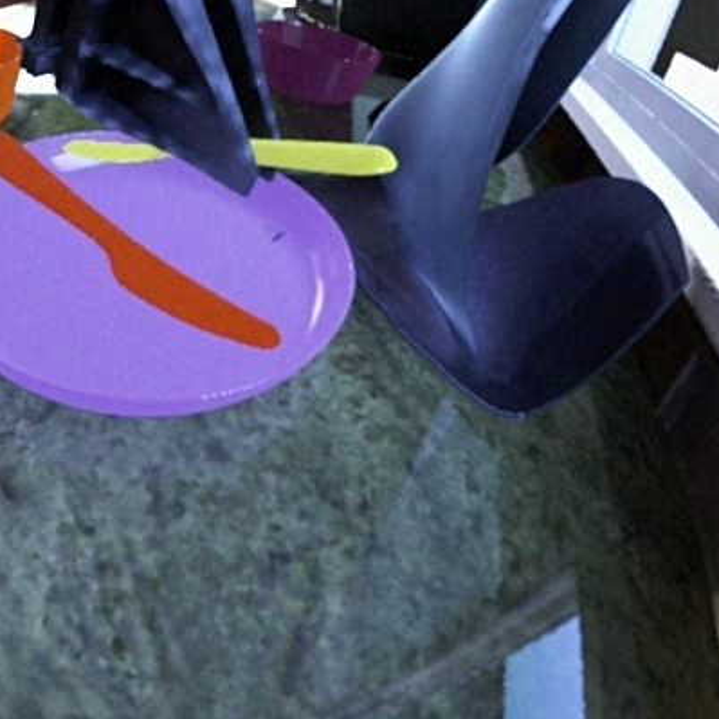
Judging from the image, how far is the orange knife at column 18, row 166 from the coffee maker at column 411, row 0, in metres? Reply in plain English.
The distance is about 0.481 meters.

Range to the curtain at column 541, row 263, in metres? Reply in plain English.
It's 0.254 meters away.

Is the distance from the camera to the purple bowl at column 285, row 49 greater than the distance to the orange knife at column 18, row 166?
yes

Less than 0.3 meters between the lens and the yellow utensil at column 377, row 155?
yes

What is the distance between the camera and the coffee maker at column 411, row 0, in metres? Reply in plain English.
Roughly 0.510 meters from the viewpoint.

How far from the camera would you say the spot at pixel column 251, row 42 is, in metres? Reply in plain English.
It's roughly 0.175 meters from the lens.

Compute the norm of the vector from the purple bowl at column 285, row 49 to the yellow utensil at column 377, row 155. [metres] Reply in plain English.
That's roughly 0.302 meters.

